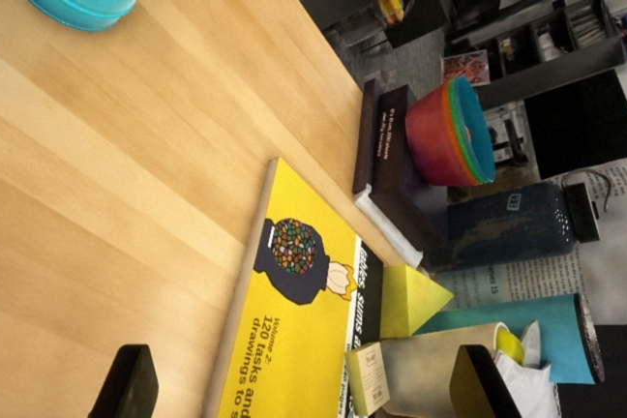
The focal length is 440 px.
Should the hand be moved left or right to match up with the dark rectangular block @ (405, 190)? right
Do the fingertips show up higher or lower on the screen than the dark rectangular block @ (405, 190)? lower
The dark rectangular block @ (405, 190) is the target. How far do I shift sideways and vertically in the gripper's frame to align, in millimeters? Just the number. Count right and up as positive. [111, -107]
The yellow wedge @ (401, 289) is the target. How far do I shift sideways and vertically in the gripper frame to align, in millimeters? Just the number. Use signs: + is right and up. [107, -198]
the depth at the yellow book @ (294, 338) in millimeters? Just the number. 324
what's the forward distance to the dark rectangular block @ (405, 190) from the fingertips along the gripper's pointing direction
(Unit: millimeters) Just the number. 305
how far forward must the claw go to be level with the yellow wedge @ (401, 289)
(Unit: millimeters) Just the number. 255
